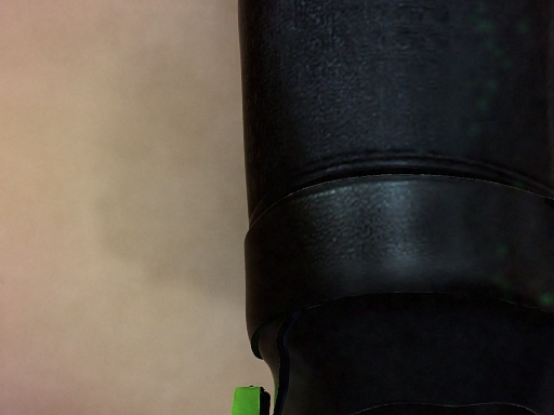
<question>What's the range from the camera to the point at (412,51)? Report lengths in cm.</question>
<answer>around 11.6 cm</answer>
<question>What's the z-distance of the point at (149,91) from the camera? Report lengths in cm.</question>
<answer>around 23.4 cm</answer>
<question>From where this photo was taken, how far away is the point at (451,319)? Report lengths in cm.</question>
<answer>around 9.7 cm</answer>
